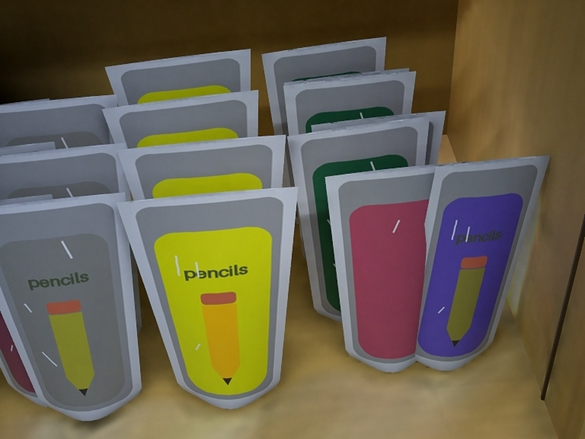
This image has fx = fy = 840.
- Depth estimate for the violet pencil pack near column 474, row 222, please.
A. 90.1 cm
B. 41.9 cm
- B. 41.9 cm
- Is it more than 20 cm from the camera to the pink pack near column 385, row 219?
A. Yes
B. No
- A. Yes
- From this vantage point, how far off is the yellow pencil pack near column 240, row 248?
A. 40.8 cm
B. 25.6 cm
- A. 40.8 cm
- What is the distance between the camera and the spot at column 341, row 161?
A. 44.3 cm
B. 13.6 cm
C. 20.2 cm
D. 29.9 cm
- A. 44.3 cm
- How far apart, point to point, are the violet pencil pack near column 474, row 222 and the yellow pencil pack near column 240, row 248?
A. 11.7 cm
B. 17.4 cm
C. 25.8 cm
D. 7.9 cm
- A. 11.7 cm
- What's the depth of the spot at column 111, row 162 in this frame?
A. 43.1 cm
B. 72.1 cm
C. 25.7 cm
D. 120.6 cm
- A. 43.1 cm
